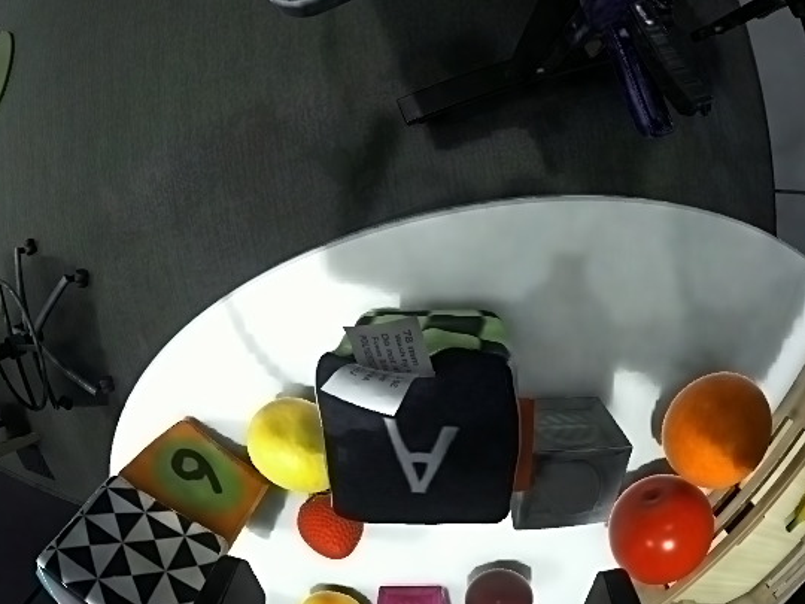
Determine the axial distance between the fingertips and the spot at (796, 503). Report lengths in centimeters. Roughly is fine.
Answer: 12 cm.
Determine whether the red apple at pixel (680, 524) is positioned to the right of the gripper in the frame.
Answer: Yes.
From the tips of the fingers, how far forward along the approach axis is the red apple at pixel (680, 524) (centimeters)? Roughly is fine.
Answer: 7 cm.
